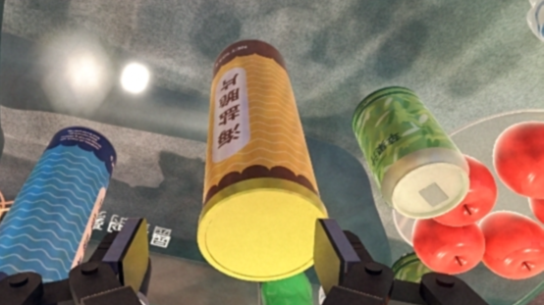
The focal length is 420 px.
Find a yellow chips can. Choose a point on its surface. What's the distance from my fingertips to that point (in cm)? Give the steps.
Where the fingertips would meet: pixel (231, 239), depth: about 17.0 cm
Yellow chips can: pixel (241, 215), depth: about 21.0 cm
Ahead = object depth - fingertip depth = 21.0 - 17.0 = 4.0 cm
Right of the fingertips: about 0.5 cm
Down from the fingertips: about -0.5 cm
Total distance = sqrt(ahead^2 + right^2 + down^2) = sqrt(4.0^2 + 0.5^2 + (-0.5)^2) = 4.1 cm
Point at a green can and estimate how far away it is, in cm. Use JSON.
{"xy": [413, 147], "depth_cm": 30.8}
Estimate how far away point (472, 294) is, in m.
0.11
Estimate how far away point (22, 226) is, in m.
0.30
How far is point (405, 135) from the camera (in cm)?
32.1
